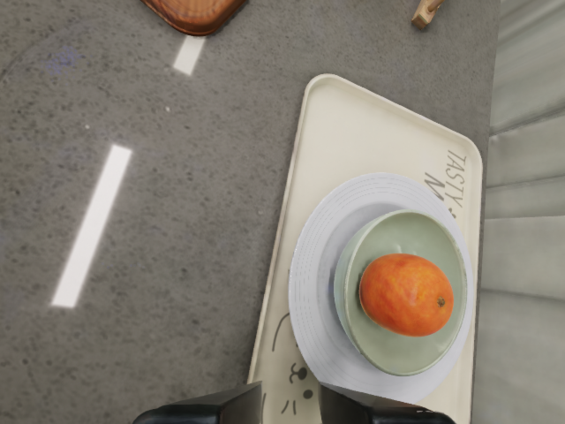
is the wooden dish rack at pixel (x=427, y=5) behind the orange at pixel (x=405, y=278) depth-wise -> Yes
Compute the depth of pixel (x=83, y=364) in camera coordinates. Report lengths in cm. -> 19.2 centimeters
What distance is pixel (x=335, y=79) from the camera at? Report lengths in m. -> 0.284 meters
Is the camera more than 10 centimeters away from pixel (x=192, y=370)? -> Yes
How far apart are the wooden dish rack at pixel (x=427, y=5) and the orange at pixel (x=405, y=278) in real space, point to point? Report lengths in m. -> 0.370 meters
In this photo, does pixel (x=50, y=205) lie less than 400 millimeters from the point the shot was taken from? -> Yes
